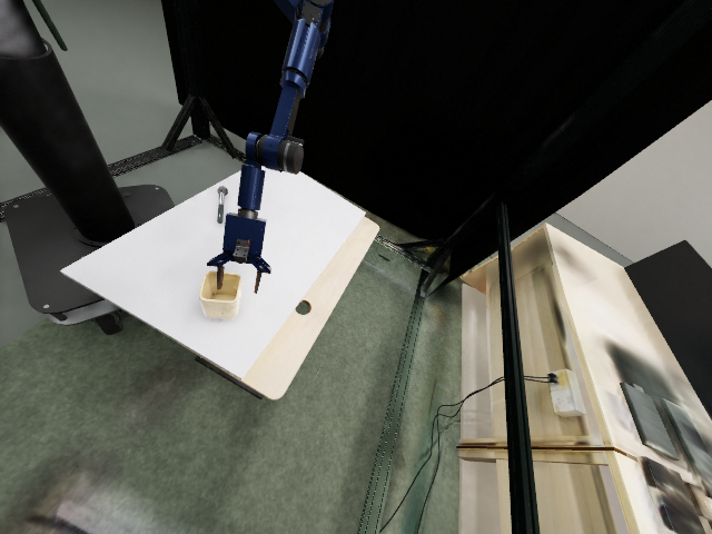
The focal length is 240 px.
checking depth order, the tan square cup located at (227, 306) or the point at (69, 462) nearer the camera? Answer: The tan square cup located at (227, 306).
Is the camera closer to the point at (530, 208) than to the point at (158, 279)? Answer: No.
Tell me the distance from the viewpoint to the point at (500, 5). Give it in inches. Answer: Roughly 45.7 in.
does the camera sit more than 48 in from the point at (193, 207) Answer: No.
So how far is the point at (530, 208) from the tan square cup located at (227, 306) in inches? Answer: Roughly 71.0 in.
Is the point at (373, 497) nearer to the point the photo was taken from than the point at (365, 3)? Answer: Yes.
